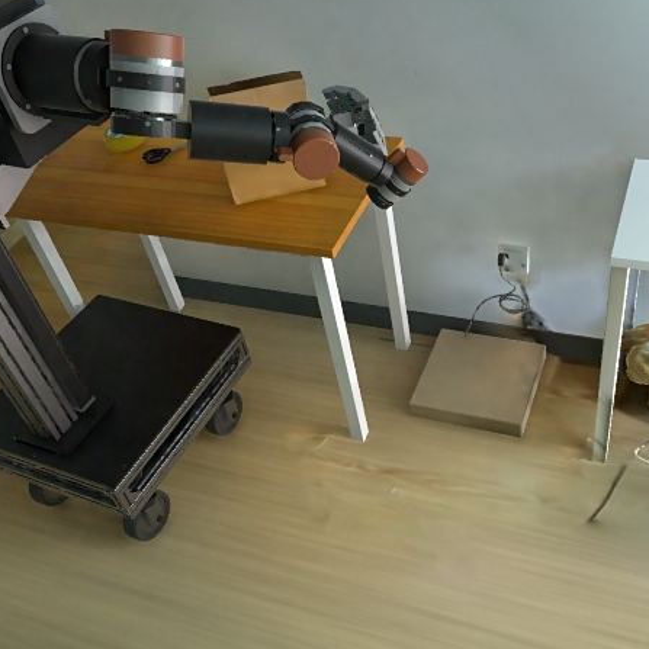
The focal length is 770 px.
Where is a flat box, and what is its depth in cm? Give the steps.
Pixel: (487, 381)
Opposite edges: (424, 369), (535, 391)
Size in pixels = √((535 - 424)² + (391 - 369)²) = 113 px
Real size ≈ 34.7 cm
Depth = focal length × real size / size in pixels = 770 × 34.7 / 113 = 236.5 cm
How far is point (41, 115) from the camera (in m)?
1.463
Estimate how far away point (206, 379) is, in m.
2.049
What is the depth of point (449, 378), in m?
2.332
